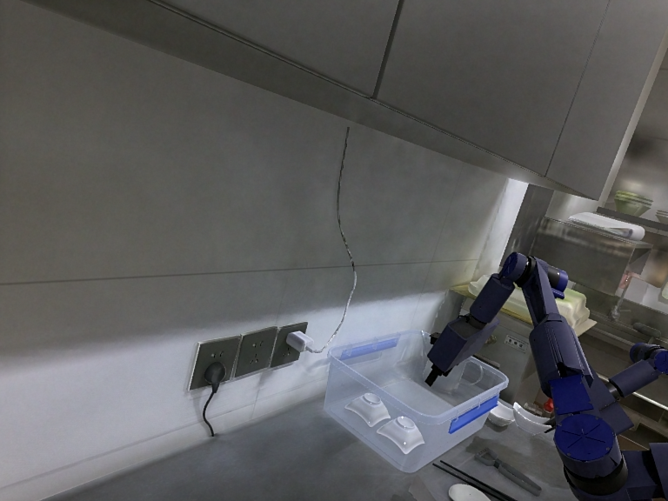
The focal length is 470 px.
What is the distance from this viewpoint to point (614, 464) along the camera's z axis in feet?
1.708

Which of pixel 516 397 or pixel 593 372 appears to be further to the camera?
pixel 516 397

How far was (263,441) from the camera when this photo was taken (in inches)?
34.90

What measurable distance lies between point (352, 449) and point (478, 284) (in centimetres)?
71.0

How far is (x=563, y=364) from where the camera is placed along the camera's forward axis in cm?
62.1

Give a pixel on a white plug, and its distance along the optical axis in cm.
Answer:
[297, 337], 91.0 cm

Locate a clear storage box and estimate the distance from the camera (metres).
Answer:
(389,417), 0.911 metres

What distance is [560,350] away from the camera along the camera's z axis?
0.627 meters

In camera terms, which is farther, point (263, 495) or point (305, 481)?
point (305, 481)

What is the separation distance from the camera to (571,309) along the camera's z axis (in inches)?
51.20

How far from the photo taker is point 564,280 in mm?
807

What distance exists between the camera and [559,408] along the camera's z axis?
1.894 ft

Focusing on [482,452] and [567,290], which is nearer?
[482,452]

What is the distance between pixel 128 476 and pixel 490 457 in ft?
2.451

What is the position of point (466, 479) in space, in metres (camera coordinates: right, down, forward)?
(0.266, 0.460, 0.941)

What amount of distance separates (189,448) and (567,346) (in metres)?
0.633

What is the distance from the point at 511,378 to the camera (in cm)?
137.3

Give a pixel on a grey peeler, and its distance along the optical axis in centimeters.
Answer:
[534,490], 95.1 centimeters

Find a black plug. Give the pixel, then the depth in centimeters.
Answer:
(219,371), 78.7 centimeters

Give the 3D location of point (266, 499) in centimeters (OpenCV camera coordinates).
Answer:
(-10.8, 39.9, 75.0)

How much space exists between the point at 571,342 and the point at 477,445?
0.540 m
